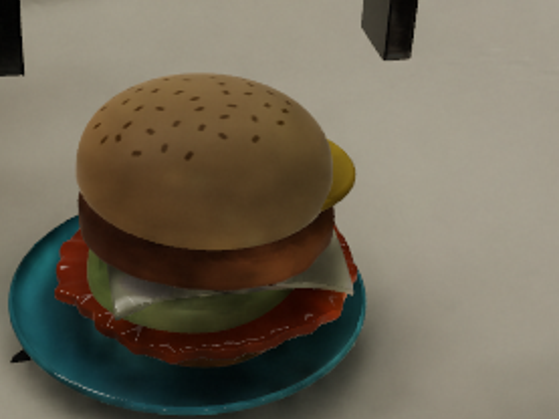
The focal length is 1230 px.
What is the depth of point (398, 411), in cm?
32.0
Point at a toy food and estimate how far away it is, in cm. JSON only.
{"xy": [271, 325], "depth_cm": 31.2}
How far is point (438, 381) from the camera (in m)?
0.331
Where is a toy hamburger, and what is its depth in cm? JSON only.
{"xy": [162, 186], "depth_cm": 28.9}
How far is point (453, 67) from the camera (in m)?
0.490
